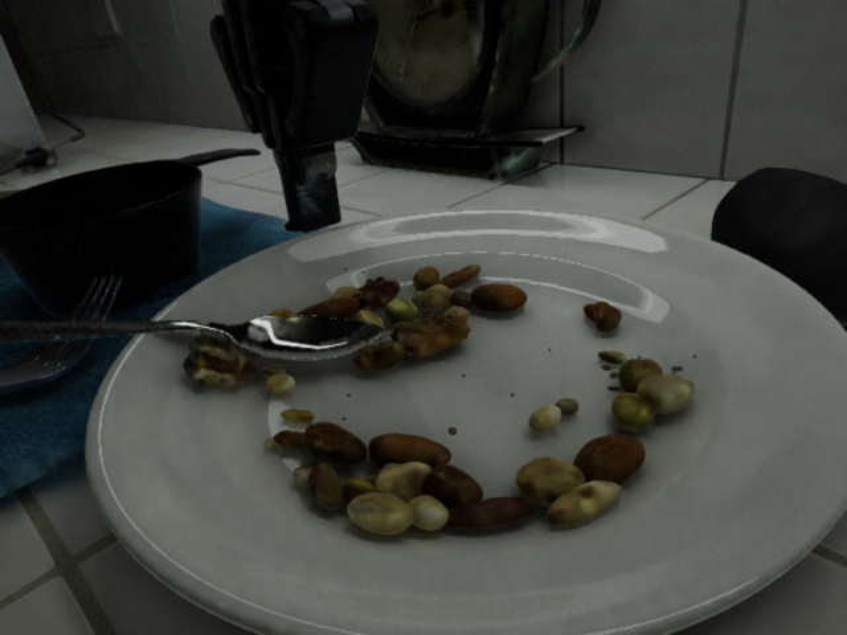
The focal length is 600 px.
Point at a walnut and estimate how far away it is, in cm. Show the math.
Location: (220, 361)
Endpoints: (190, 341), (242, 383)
Apparent span = √((242 - 190)² + (383 - 341)²) = 67 px
True span ≈ 2.1 cm
Distance = focal length × true span / apparent span = 600 × 2.1 / 67 = 18.8 cm
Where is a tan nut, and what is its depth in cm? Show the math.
Location: (544, 482)
Endpoints: (524, 493), (571, 463)
Apparent span = √((571 - 524)² + (493 - 463)²) = 56 px
True span ≈ 1.3 cm
Distance = focal length × true span / apparent span = 600 × 1.3 / 56 = 13.9 cm
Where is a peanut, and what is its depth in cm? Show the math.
Location: (679, 392)
Endpoints: (639, 394), (693, 394)
Apparent span = 693 - 639 = 54 px
True span ≈ 1.3 cm
Distance = focal length × true span / apparent span = 600 × 1.3 / 54 = 14.4 cm
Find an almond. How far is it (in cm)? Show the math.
Location: (447, 491)
Endpoints: (429, 473), (476, 502)
Apparent span = √((476 - 429)² + (502 - 473)²) = 55 px
True span ≈ 1.3 cm
Distance = focal length × true span / apparent span = 600 × 1.3 / 55 = 14.2 cm
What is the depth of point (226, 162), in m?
0.575
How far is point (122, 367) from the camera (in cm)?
17.9
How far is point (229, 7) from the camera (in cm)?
24.9
